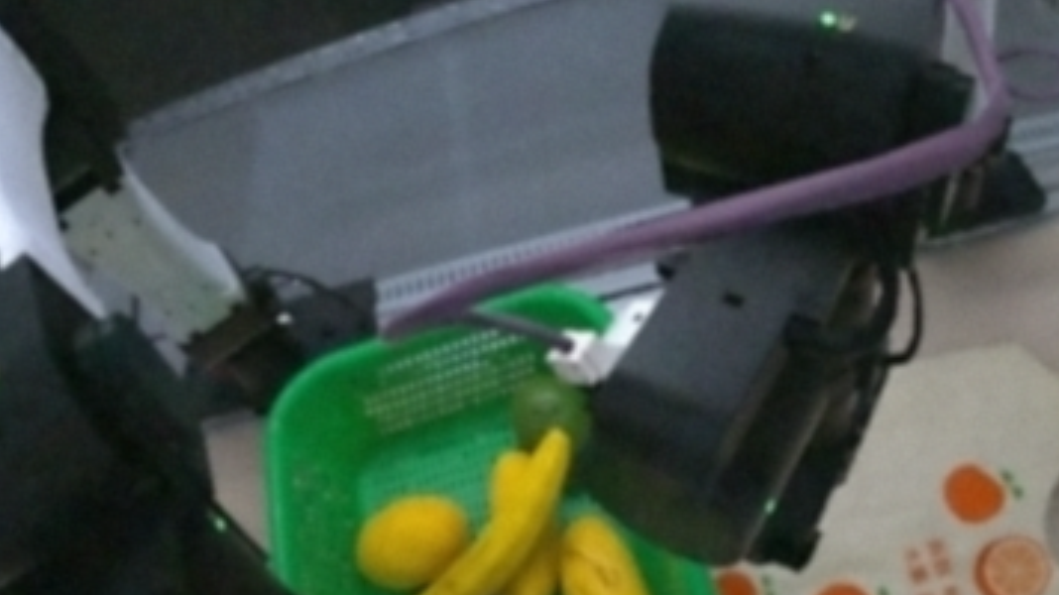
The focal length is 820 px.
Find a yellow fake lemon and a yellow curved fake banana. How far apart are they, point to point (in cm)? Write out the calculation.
Yellow fake lemon: pixel (438, 542), depth ~ 55.2 cm
Yellow curved fake banana: pixel (525, 510), depth ~ 51.2 cm
Offset in the image plane ~ 6.4 cm
Depth offset = 55.2 - 51.2 = 4.0 cm
Distance = sqrt(offset in the image plane**2 + depth offset**2) = sqrt(6.4**2 + 4.0**2) = 7.5 cm
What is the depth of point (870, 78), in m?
0.165
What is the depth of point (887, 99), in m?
0.163
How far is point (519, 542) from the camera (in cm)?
51.1
